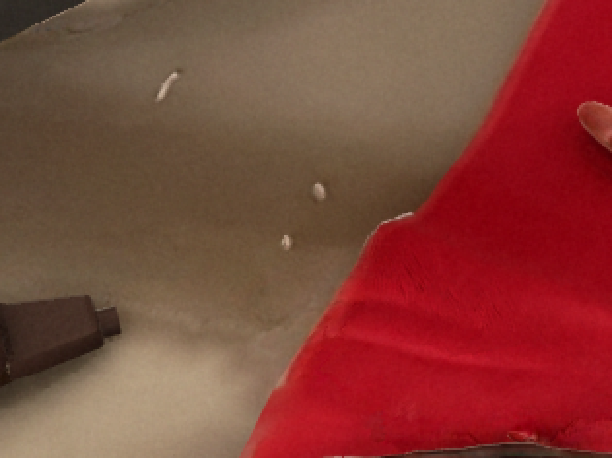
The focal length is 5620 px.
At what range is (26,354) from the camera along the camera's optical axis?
147.2 centimetres

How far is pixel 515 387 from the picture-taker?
1410 mm

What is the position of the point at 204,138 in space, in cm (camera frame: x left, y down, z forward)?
(2.7, -2.4, 151.6)

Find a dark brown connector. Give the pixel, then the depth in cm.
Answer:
(30, 340), 147.6 cm

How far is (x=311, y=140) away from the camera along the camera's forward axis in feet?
4.92

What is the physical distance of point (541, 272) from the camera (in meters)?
1.42

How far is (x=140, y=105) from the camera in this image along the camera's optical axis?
5.035ft

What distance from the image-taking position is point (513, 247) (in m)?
1.44

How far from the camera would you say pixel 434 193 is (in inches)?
57.44

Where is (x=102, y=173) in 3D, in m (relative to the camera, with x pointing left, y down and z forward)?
(0.055, -0.015, 1.524)

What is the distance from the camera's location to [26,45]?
156.9 cm
